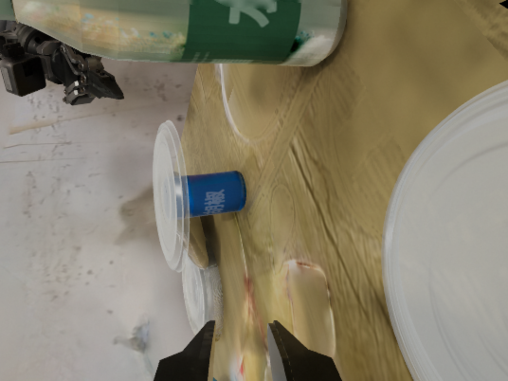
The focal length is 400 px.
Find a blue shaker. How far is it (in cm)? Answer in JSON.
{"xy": [201, 200], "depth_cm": 37.0}
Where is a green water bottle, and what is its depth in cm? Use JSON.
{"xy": [279, 27], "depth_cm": 20.9}
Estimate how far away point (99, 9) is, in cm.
18.0
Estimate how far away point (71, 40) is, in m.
0.193
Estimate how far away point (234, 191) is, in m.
0.378
